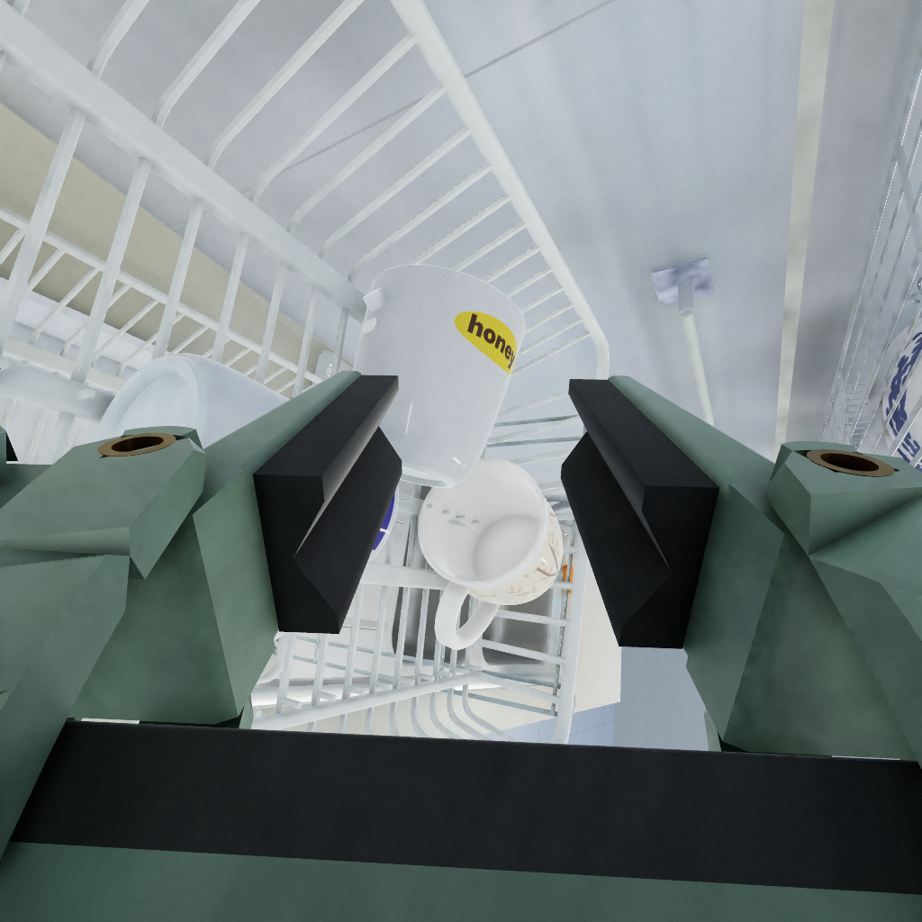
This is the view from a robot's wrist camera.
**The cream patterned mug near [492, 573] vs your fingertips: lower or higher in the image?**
lower

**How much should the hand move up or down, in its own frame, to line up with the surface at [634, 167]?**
up 0.104 m

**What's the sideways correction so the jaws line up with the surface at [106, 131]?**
left 0.132 m

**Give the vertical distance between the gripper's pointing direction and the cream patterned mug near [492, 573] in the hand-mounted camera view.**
down 0.181 m

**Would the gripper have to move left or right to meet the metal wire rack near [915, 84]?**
right

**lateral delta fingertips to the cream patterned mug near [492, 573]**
right 0.010 m

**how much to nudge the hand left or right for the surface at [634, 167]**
right 0.122 m

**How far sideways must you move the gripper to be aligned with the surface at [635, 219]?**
right 0.138 m

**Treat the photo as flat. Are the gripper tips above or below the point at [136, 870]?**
above

